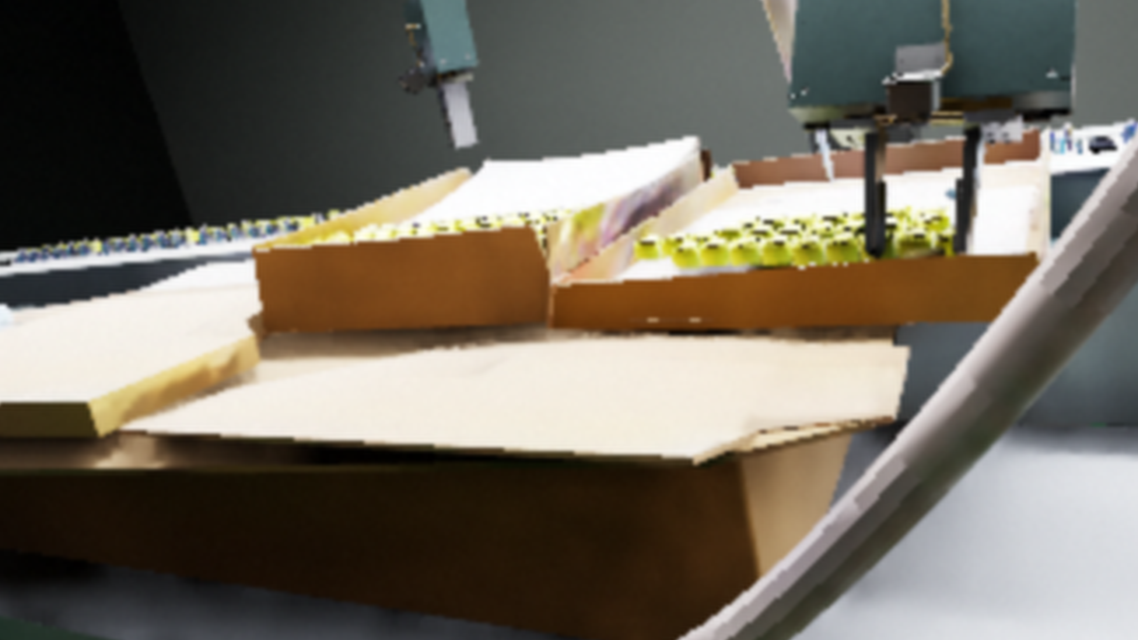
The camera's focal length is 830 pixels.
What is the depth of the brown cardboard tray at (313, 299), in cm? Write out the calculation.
Real size ≈ 28.6 cm
Edge pixels: (252, 263), (623, 236)
Size in the image = sqrt((623 - 252)^2 + (263 - 236)^2) = 372 px
Distance = focal length * real size / size in the image = 830 * 28.6 / 372 = 63.8 cm
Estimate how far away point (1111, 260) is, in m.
0.210
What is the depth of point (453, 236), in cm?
55.8
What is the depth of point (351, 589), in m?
0.507
